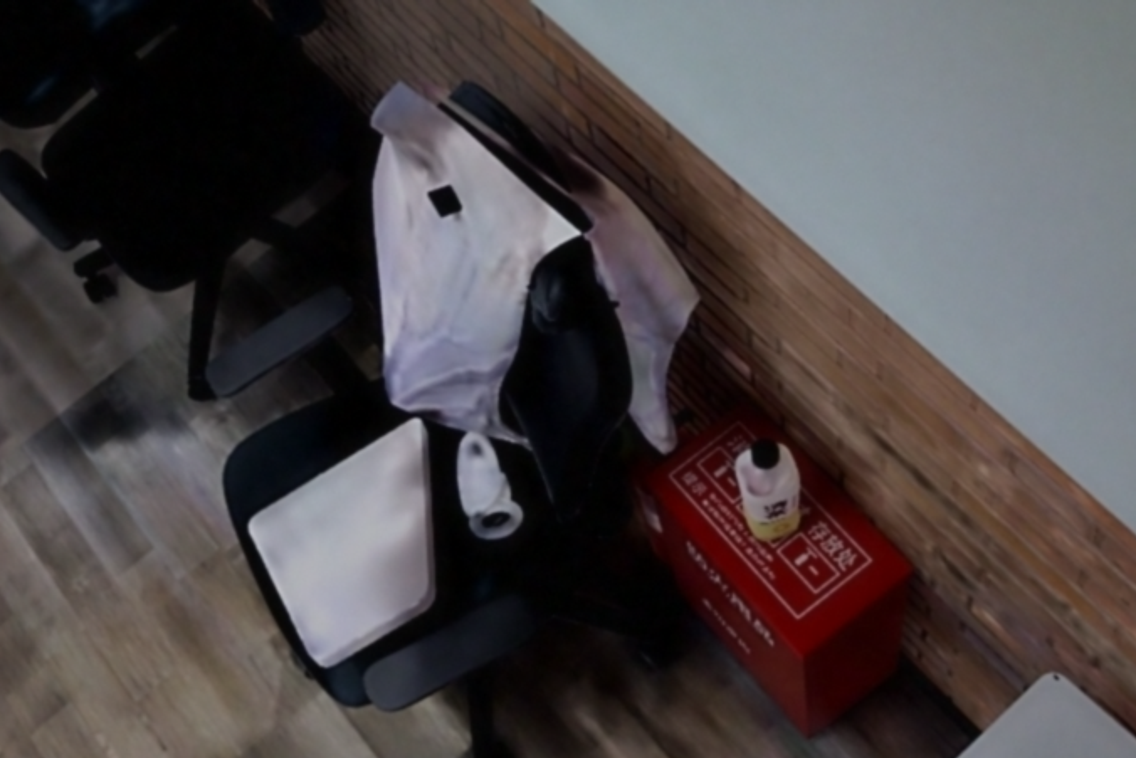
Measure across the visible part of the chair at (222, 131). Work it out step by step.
Physical size ≈ 61.0 cm
Edge pixels: (21, 216), (336, 84)
Size in the image = √((336 − 21)² + (216 − 84)²) = 342 px
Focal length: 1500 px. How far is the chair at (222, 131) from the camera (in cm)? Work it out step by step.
Depth = focal length × physical size / size in the image = 1500 × 61.0 / 342 = 267.5 cm
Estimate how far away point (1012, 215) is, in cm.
96.8
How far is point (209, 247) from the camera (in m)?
2.664
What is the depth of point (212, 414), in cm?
306.2
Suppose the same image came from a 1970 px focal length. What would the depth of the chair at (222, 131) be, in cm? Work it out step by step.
Depth = focal length × physical size / size in the image = 1970 × 61.0 / 342 = 351.4 cm
